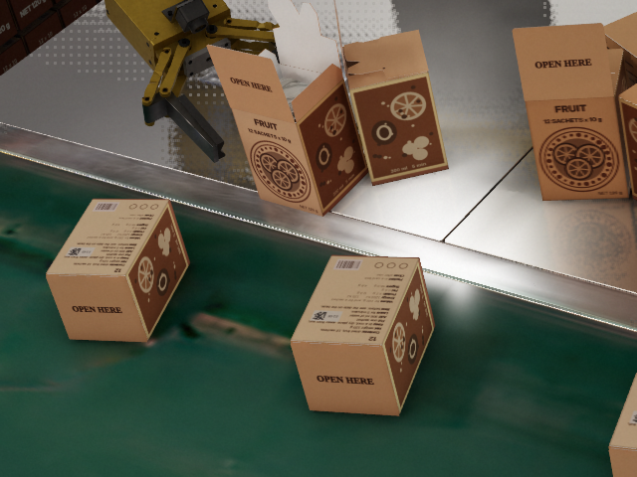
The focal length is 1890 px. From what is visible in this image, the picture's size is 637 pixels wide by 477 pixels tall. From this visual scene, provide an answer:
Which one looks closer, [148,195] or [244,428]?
[244,428]

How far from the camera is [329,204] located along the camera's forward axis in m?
1.65

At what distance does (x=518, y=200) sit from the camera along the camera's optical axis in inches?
63.39

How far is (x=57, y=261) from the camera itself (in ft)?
5.11

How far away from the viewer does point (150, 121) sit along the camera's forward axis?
1684 mm

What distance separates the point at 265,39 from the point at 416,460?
1.605 ft

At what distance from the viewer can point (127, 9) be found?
1730 millimetres

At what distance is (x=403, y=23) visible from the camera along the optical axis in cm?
188.9

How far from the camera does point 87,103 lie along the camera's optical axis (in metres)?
1.90

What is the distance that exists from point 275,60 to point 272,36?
0.06m

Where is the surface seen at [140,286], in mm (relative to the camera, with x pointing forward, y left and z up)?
(1547, 145, -39)

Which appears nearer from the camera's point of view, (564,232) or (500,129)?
(564,232)

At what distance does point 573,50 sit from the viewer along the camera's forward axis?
1498 mm

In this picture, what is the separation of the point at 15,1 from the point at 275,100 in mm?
1309

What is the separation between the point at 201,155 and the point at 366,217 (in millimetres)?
212

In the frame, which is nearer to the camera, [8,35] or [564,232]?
[564,232]

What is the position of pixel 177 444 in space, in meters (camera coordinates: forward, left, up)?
(1.453, 0.108, -0.159)

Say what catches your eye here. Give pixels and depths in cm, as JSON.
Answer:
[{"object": "closed tan box", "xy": [349, 358], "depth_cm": 139.9}]
